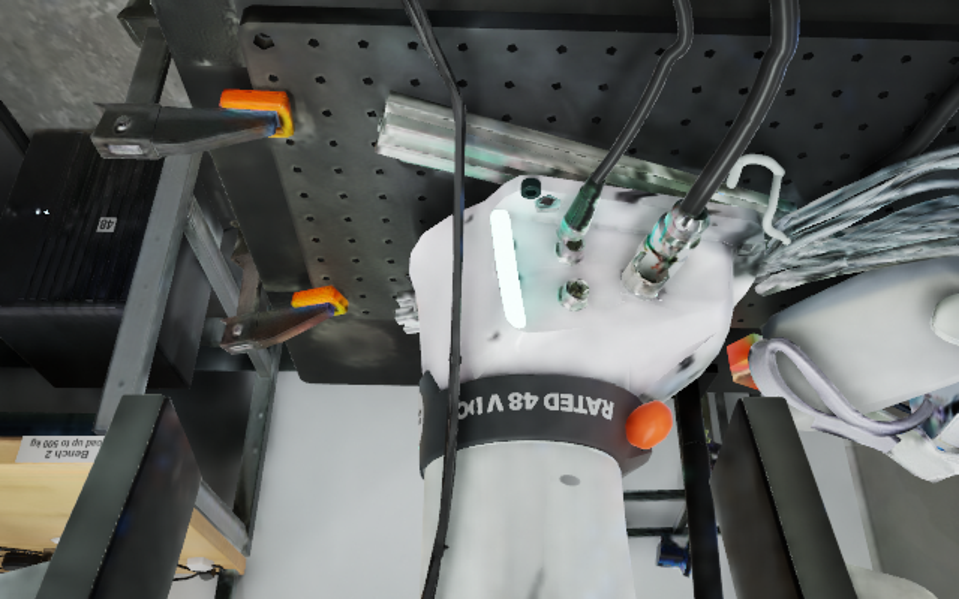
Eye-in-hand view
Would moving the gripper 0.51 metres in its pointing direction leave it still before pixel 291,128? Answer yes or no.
No.
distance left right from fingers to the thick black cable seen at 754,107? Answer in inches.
About 5.2 inches right, I think.
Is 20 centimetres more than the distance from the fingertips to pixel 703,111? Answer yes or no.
No.
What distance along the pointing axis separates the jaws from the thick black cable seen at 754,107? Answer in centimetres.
The thick black cable seen at 754,107: 24.5 centimetres.
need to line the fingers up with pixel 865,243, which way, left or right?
Right!
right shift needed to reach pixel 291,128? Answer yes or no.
No.
